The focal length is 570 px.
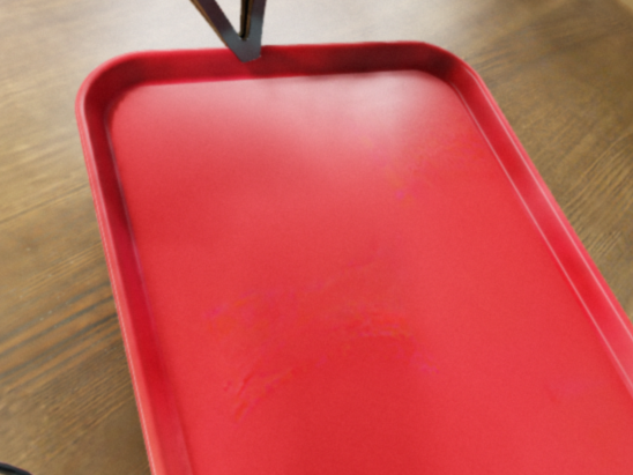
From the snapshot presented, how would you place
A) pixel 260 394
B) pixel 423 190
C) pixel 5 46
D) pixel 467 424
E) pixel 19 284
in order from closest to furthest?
pixel 260 394, pixel 467 424, pixel 19 284, pixel 423 190, pixel 5 46

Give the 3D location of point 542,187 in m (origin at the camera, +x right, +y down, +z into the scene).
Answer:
(0.163, -0.036, 0.403)

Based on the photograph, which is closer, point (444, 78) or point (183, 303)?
point (183, 303)

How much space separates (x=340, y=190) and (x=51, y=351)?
7.74 inches

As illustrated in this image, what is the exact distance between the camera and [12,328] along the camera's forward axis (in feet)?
1.06

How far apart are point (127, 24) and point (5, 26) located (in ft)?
0.30

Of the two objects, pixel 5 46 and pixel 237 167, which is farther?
pixel 5 46

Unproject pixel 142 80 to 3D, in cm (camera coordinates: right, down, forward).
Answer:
(-11.4, -10.3, 37.1)

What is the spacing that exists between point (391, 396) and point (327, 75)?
0.24 m

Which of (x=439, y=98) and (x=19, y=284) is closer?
(x=19, y=284)

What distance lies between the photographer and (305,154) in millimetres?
379

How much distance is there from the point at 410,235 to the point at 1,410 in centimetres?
25.3

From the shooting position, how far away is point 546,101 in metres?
0.60

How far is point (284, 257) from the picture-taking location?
33.5cm

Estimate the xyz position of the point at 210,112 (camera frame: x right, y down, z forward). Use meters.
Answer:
(-0.070, -0.083, 0.375)

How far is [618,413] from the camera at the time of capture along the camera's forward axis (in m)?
0.34

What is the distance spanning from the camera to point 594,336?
368 millimetres

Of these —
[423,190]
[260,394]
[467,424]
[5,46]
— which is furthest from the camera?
[5,46]

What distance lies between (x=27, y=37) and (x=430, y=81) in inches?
12.53

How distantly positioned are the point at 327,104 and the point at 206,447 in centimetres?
24.6

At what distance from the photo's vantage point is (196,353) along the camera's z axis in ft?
0.96

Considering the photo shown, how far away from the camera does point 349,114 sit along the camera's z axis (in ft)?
1.34

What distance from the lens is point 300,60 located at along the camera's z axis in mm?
411
